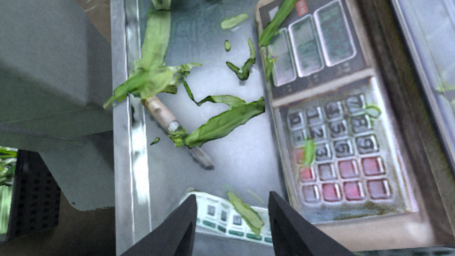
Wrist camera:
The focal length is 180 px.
- In a straight line, how far is the loose leaf at pixel <158, 76> from the fingertips? Reply in plain English.
- Distance from the fingertips to the loose leaf at pixel <158, 76>: 7.8 inches.
- Operator question: how far should I jog the arm left/right and up/down to center on the green leaf at pixel <284, 5>? Use a full sentence.
- The in-plane displacement between the gripper axis and the green leaf at pixel <284, 5> amounts to 2.7 inches right and 5.0 inches up.
- Tell me the up/down offset of the spot at <10, 54> relative to the end effector's line of sight in the wrist image. Use a full sentence.
- In the tool frame, the up-or-down offset from the tool line to the spot at <10, 54> is 2.9 inches up.
- In the direction the gripper is pointing, how far off is the green leaf at pixel <284, 5>? Use a full sentence.
- For the fingertips to be even with the green leaf at pixel <284, 5>, the arm must advance 8.3 inches.
- The spot at <201, 64> closer than 20 inches to the fingertips? (yes/no)
- Yes.
- Lateral shift needed to align the end effector with the spot at <10, 54>? Use a full sentence.
- With respect to the gripper tips, the lateral displacement of the spot at <10, 54> is 8.8 inches left.
